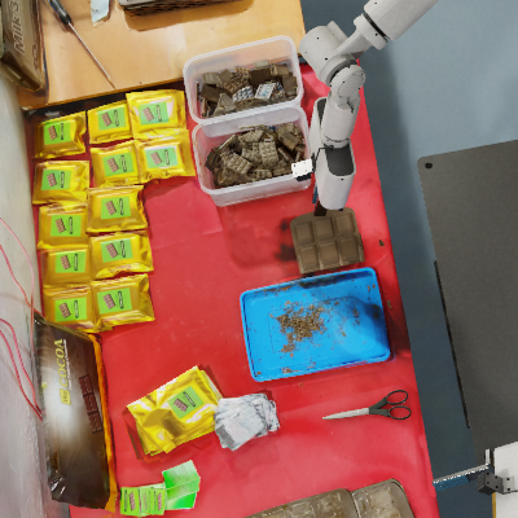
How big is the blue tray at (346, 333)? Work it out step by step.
Physical size ~ 23.2 cm
Edges: (243, 337), (383, 312)
Size in the image = sqrt((383 - 243)**2 + (337 - 312)**2) = 142 px
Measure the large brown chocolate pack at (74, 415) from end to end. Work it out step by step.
Physical size ~ 29.6 cm
Edges: (65, 326), (84, 507)
Size in the image = sqrt((84 - 65)**2 + (507 - 326)**2) = 182 px
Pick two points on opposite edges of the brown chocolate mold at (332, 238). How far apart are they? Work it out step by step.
Physical size ~ 11.1 cm
Edges: (294, 247), (359, 233)
Size in the image = sqrt((359 - 294)**2 + (247 - 233)**2) = 66 px
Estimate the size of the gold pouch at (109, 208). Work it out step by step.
Physical size ~ 9.1 cm
Edges: (88, 210), (142, 207)
Size in the image = sqrt((142 - 88)**2 + (210 - 207)**2) = 54 px
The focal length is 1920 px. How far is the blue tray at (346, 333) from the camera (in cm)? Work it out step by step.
Depth = focal length * physical size / size in the image = 1920 * 23.2 / 142 = 313.7 cm
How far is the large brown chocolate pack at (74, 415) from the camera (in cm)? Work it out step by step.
Depth = focal length * physical size / size in the image = 1920 * 29.6 / 182 = 312.3 cm
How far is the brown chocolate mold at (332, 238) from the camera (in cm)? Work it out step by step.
Depth = focal length * physical size / size in the image = 1920 * 11.1 / 66 = 322.9 cm
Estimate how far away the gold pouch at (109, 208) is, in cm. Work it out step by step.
Depth = focal length * physical size / size in the image = 1920 * 9.1 / 54 = 323.6 cm
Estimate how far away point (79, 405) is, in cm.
302.6
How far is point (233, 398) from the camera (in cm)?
308.4
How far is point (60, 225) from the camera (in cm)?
323.5
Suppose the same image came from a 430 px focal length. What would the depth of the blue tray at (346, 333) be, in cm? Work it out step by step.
Depth = focal length * physical size / size in the image = 430 * 23.2 / 142 = 70.3 cm
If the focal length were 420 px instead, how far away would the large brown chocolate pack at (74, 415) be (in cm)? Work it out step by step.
Depth = focal length * physical size / size in the image = 420 * 29.6 / 182 = 68.3 cm
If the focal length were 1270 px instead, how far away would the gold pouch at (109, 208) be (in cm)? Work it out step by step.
Depth = focal length * physical size / size in the image = 1270 * 9.1 / 54 = 214.0 cm
